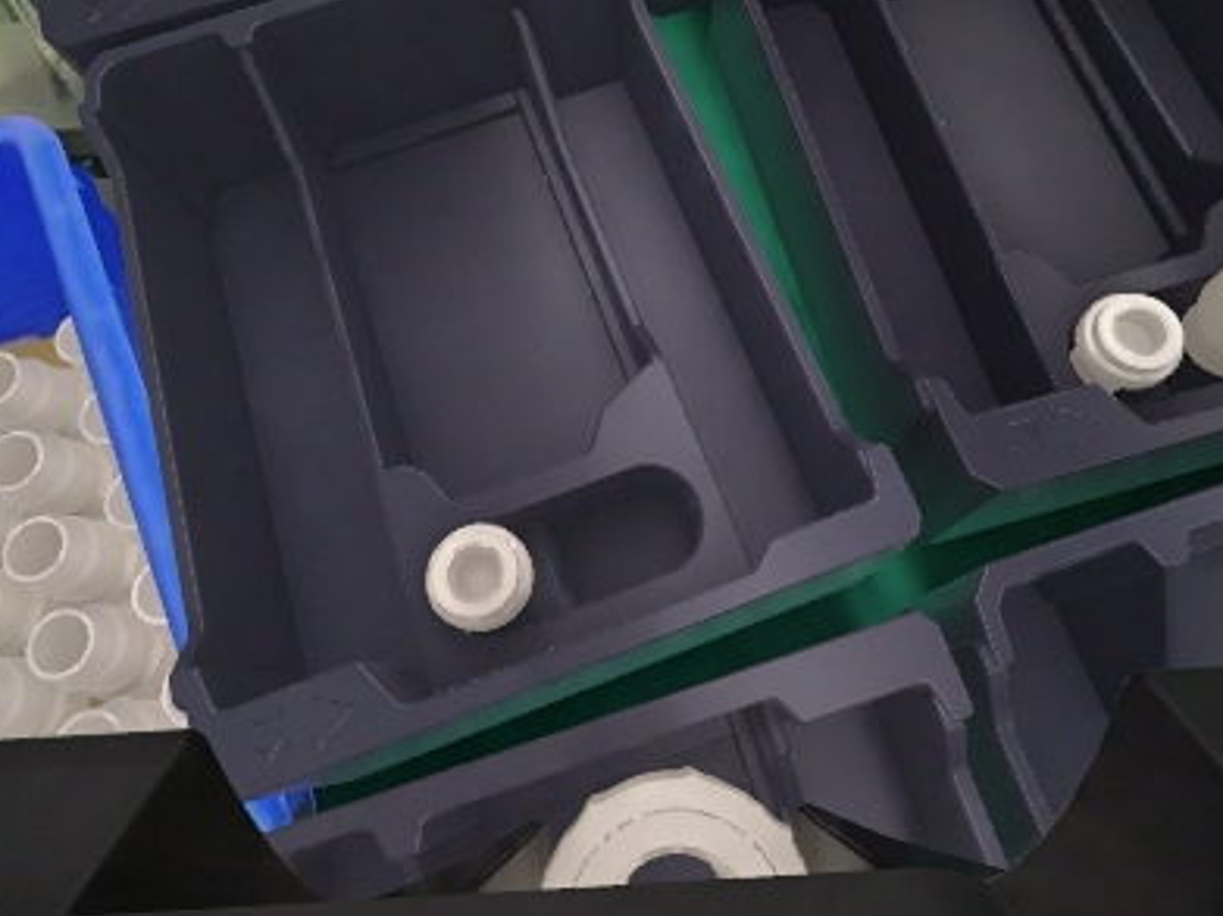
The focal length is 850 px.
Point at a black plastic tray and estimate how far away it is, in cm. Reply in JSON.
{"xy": [401, 304], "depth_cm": 34.3}
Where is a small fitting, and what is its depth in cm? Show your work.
Location: (1133, 323)
Edges: (1126, 293), (1126, 386)
Span in pixels = 386 - 293 = 93 px
Real span ~ 3.0 cm
Distance from the camera = focal length * real span / span in pixels = 850 * 3.0 / 93 = 27.4 cm
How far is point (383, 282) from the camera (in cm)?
34.7
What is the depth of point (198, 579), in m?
0.25
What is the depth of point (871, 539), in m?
0.23
